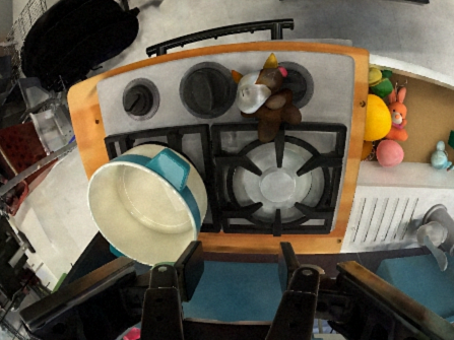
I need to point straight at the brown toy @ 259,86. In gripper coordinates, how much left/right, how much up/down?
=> 0.5 inches right, 4.5 inches up.
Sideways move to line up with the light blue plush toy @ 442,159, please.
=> 14.0 inches right.
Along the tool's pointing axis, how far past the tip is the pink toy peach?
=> 6.1 inches.
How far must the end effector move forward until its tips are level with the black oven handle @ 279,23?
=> 4.7 inches.
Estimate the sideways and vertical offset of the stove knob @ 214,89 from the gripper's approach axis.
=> 1.1 inches left, 4.9 inches up.
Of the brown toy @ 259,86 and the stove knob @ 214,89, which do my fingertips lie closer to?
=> The brown toy.
